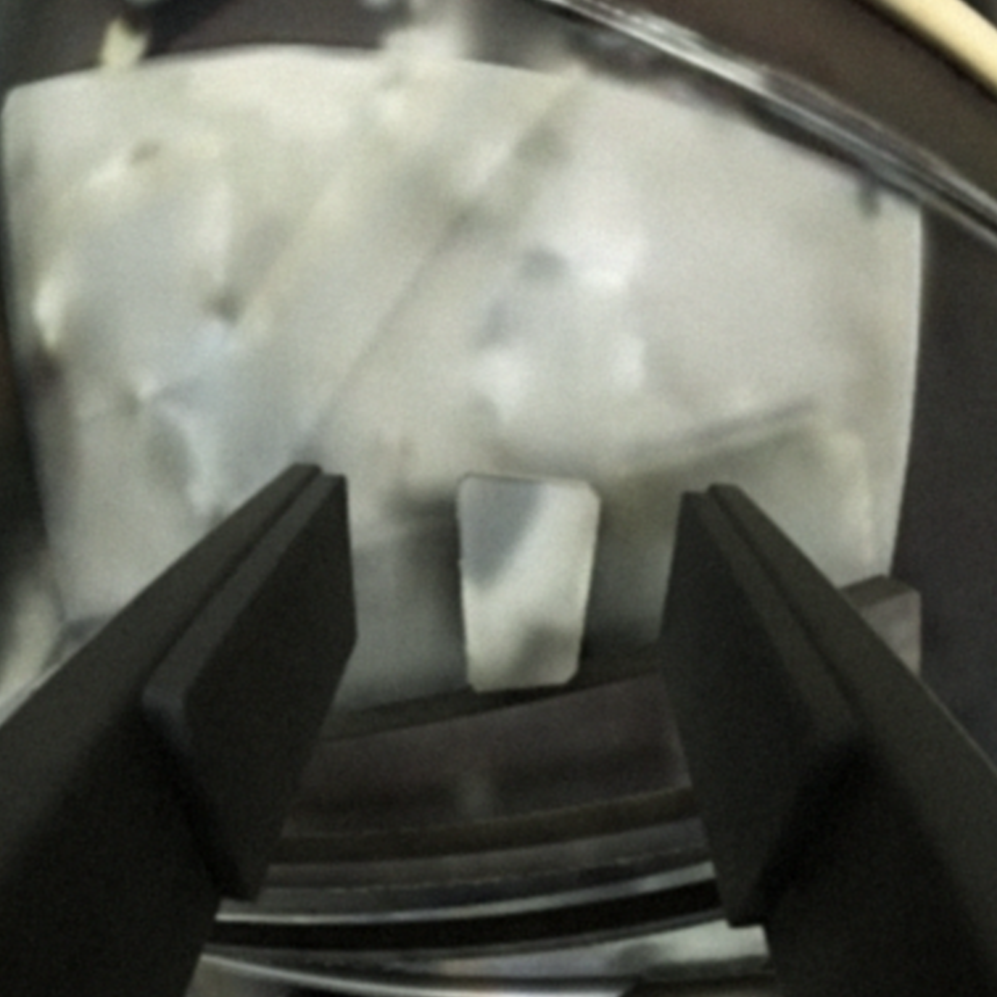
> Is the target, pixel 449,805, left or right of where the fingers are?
The lateral correction needed for pixel 449,805 is to the left.
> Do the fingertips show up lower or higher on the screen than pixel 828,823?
In the picture, the fingertips appear higher than pixel 828,823.
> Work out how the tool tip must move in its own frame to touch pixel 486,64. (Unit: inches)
My fingers reach pixel 486,64 once I move 0.2in to the left, 2.9in up and 2.3in forward.
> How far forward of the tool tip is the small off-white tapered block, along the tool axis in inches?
The gripper's remaining advance to be level with the small off-white tapered block is 0.9in.
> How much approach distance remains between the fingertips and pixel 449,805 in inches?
The approach depth from the fingertips to pixel 449,805 is about 0.3in.
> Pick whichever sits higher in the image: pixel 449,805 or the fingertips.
In the image, the fingertips appear higher than pixel 449,805.
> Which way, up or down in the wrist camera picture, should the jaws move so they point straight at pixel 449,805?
As shown by the wrist cam, the gripper reaches pixel 449,805 in aim by moving down.
